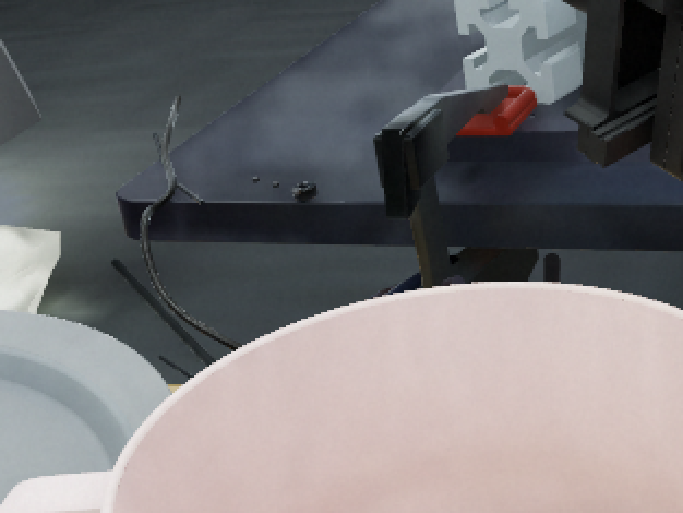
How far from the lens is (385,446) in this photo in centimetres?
30.1

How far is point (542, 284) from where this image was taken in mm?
282

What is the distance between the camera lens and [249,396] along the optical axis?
28.0 cm

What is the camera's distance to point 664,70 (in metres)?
0.310

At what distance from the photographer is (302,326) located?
0.934ft

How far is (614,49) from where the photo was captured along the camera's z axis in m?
0.307
